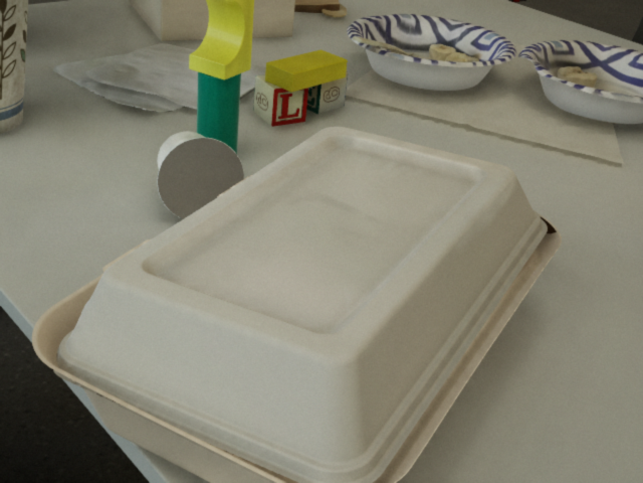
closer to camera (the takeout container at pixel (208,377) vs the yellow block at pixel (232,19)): The takeout container.
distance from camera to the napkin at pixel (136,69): 69.8 cm.
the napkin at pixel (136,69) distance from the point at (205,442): 48.0 cm.
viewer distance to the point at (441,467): 34.7 cm.
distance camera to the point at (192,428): 29.2 cm.
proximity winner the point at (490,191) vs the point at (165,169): The point at (490,191).
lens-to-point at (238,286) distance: 31.9 cm.
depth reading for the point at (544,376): 40.6 cm.
